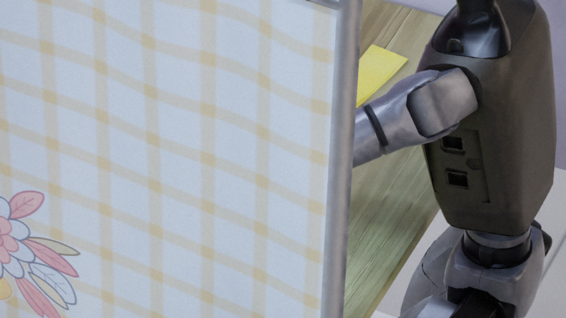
Between pixel (468, 9) and pixel (479, 1), what's the distance? Use centimeters. Return JSON. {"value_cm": 2}
What's the z-distance of pixel (494, 189) from the camera? Use centimeters. Return JSON. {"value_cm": 273}
Depth-wise, pixel (420, 36) or pixel (537, 54): which comes first? Return JSON. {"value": "pixel (537, 54)"}
At what distance from the camera does pixel (468, 9) appear? Use centimeters. Return JSON. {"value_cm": 266}
Any idea how far pixel (494, 189) is from pixel (537, 54)? Use centimeters. Return JSON. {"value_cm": 18}
Please estimate how far pixel (420, 36) lies from pixel (523, 134). Use centimeters. Return JSON. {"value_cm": 56}
